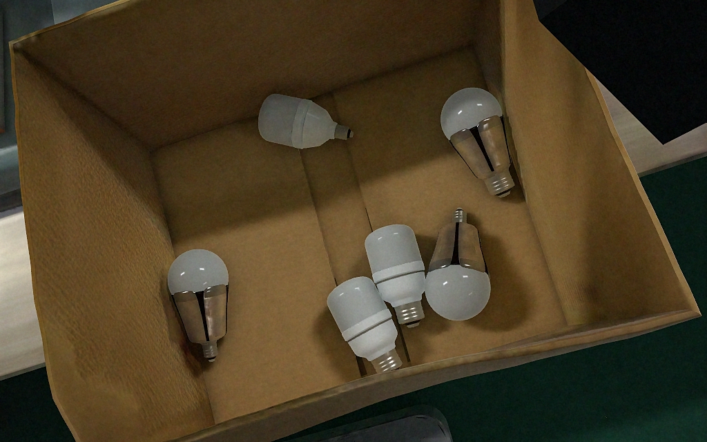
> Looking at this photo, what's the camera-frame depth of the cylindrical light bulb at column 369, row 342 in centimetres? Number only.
54.9
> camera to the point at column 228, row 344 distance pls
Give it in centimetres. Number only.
61.1
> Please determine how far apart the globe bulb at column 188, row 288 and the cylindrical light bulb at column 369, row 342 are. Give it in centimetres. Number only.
17.7
